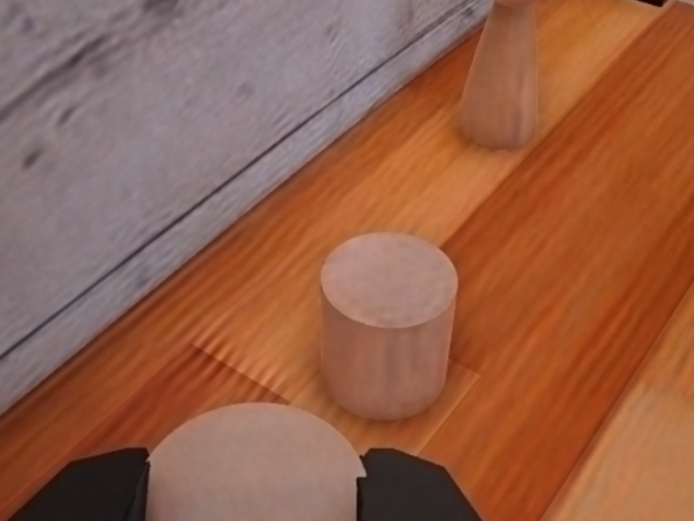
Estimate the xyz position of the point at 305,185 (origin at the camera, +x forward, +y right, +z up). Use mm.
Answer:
(267, -12, 21)

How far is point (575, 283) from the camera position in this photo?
240mm

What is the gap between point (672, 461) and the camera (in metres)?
0.201

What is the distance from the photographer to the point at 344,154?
0.913 ft

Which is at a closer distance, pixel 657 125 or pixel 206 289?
pixel 206 289

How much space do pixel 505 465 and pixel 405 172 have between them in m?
0.101

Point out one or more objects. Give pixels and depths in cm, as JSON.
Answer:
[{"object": "wooden cylinder", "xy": [391, 302], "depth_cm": 19.2}, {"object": "wooden pin", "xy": [498, 104], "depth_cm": 27.2}]

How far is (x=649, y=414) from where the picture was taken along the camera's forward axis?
0.210 meters

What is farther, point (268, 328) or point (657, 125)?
point (657, 125)

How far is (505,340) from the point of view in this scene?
226 millimetres

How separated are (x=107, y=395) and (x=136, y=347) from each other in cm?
1.5

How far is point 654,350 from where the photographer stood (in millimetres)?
224

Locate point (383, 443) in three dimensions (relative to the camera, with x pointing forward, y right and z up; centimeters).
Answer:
(20.3, 0.8, -3.9)

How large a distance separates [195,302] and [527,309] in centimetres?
8.2

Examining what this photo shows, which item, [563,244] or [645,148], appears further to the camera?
[645,148]

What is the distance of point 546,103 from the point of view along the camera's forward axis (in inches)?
11.78

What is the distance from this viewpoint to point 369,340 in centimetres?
19.1

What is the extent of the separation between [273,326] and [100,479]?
0.115 meters
